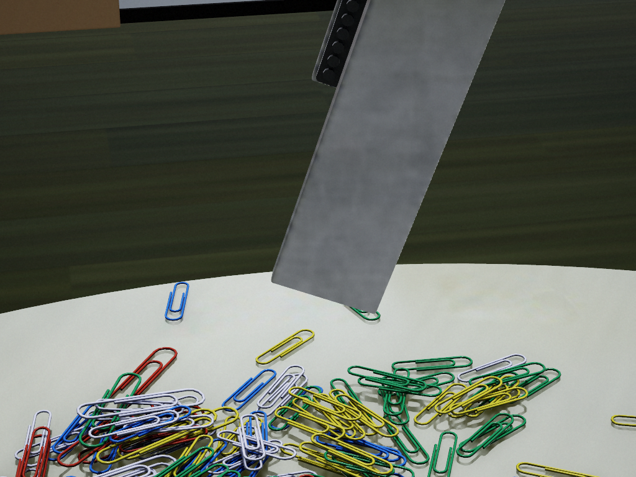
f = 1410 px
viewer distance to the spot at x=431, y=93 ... 251 mm
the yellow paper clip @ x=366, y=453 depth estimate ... 482 mm
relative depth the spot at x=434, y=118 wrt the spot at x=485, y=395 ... -261 mm
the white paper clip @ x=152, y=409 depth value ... 498 mm
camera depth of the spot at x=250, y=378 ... 536 mm
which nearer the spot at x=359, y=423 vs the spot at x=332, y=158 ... The spot at x=332, y=158
